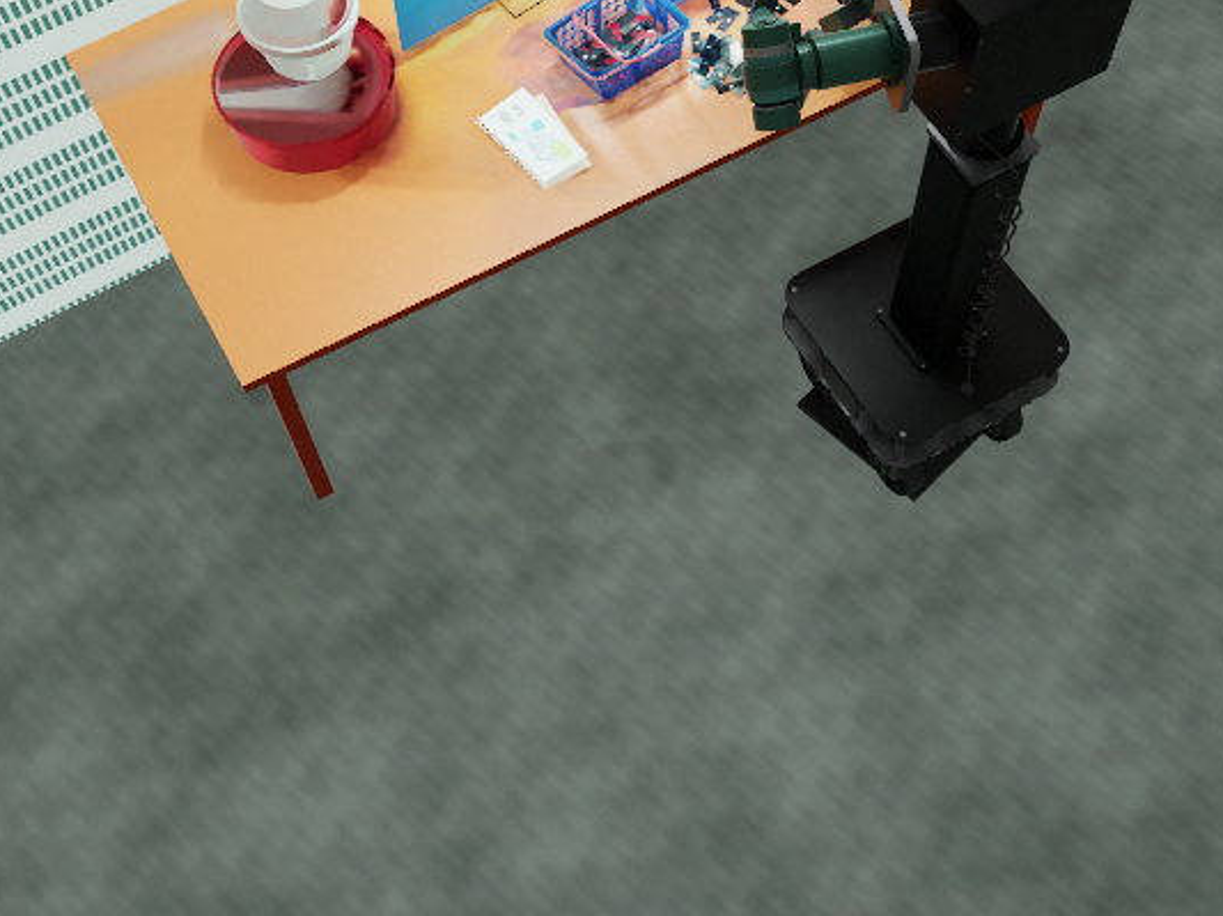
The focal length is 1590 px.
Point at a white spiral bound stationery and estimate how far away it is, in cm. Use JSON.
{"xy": [542, 136], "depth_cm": 314.3}
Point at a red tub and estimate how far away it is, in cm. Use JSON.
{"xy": [278, 134], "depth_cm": 306.2}
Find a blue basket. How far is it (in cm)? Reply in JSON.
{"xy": [641, 74], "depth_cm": 321.8}
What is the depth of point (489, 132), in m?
3.157
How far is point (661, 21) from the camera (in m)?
3.255
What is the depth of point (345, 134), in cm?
303.5
